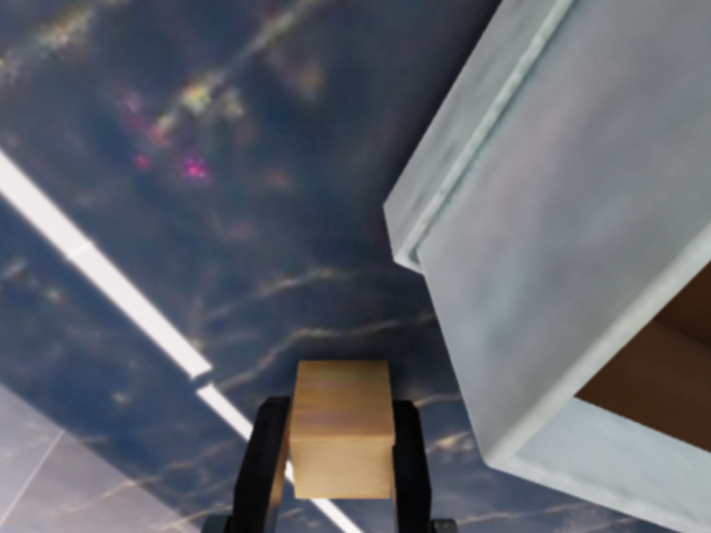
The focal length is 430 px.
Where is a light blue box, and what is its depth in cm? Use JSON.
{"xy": [491, 84], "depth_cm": 7.4}
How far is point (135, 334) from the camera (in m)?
0.137
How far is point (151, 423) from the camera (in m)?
0.158
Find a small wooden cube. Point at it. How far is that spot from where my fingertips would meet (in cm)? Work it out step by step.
Where the fingertips would meet: at (342, 419), depth: about 13.8 cm
Small wooden cube: at (327, 403), depth: about 12.6 cm
Forward = object depth - fingertip depth = 12.6 - 13.8 = -1.2 cm
Right of the fingertips: about -0.4 cm
Down from the fingertips: about -1.0 cm
Straight-line distance = sqrt(forward^2 + right^2 + down^2) = sqrt((-1.2)^2 + (-0.4)^2 + (-1.0)^2) = 1.6 cm
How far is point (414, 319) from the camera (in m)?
0.134
